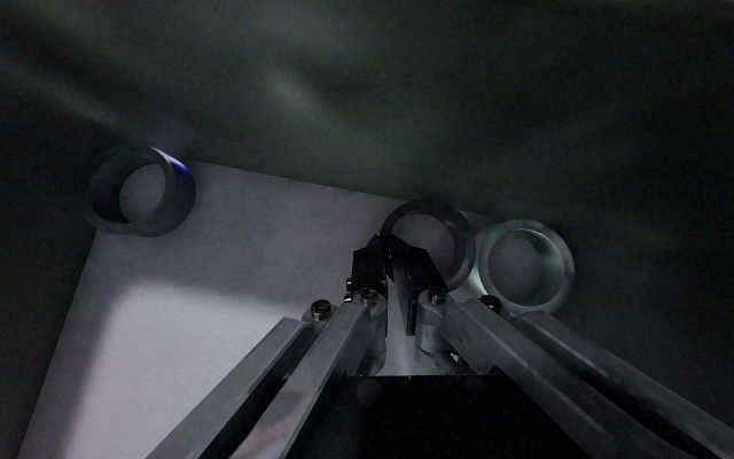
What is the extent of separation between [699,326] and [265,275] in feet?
0.606

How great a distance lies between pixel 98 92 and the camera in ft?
0.297

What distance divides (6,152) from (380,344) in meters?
0.182

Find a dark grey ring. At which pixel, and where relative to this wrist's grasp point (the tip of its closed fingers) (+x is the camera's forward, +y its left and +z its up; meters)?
(463, 257), offset (-0.011, -0.043, -0.010)

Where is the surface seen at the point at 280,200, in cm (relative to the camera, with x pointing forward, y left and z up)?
(14.2, 5.4, 1.8)

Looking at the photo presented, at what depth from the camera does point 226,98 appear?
0.079m

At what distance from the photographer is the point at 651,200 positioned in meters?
0.088

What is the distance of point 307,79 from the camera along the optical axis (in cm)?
6.4

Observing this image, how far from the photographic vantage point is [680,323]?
83 mm

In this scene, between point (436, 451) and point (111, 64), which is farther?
point (111, 64)

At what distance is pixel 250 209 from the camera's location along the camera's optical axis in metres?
0.140

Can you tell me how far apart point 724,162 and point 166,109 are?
0.190m

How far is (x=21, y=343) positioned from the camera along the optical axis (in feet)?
0.376

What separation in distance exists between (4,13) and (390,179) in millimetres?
129

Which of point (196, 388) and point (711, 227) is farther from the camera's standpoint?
point (196, 388)

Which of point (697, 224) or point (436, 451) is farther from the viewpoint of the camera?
point (697, 224)

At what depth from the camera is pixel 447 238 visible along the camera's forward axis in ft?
0.458

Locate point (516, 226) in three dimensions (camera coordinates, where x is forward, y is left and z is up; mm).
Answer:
(125, -83, 2)
